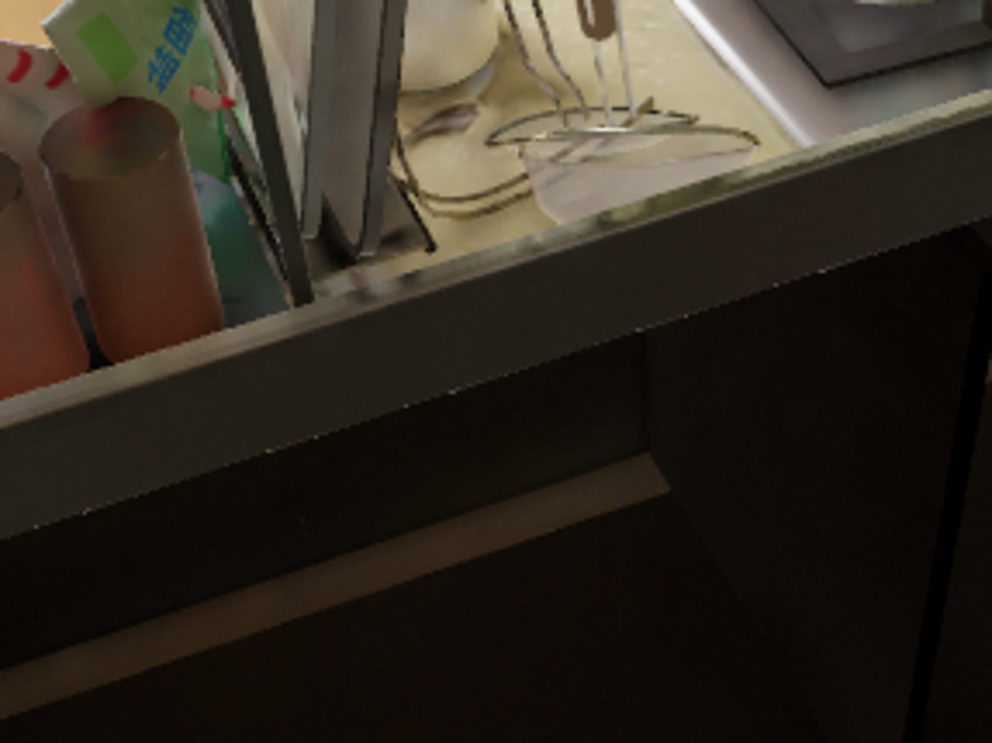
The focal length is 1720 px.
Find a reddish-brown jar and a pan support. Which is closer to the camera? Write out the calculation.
Reddish-brown jar: pixel (126, 267), depth ≈ 89.3 cm
Pan support: pixel (800, 29), depth ≈ 112.8 cm
Comparison: 89.3 < 112.8
Closer: reddish-brown jar
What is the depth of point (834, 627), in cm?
152.8
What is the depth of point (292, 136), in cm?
89.2
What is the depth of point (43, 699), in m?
1.781
